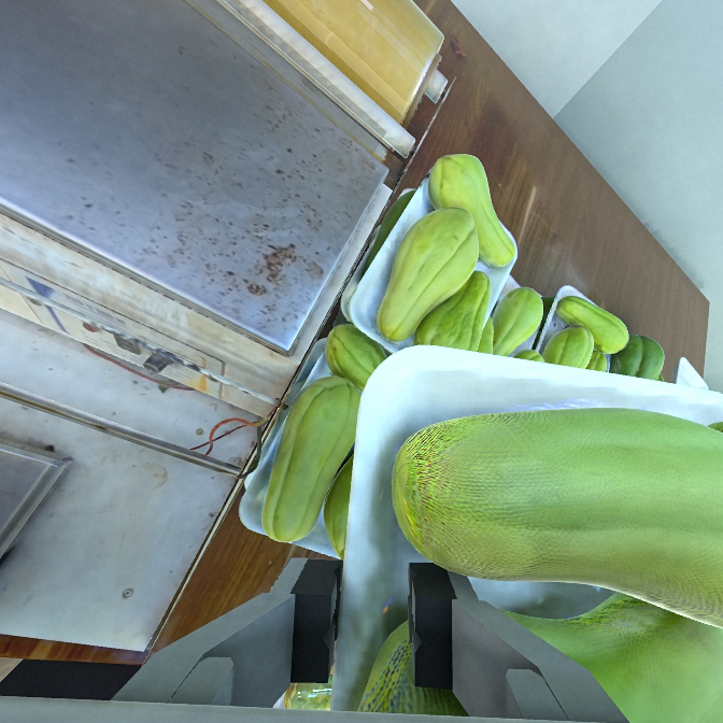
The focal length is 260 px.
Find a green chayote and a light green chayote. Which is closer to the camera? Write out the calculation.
Green chayote: at (609, 327), depth: about 37.4 cm
Light green chayote: at (648, 479), depth: about 6.4 cm
Depths: 6.4 < 37.4
Answer: light green chayote
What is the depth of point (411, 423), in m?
0.09
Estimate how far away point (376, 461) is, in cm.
7.1
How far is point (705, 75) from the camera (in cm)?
49.9
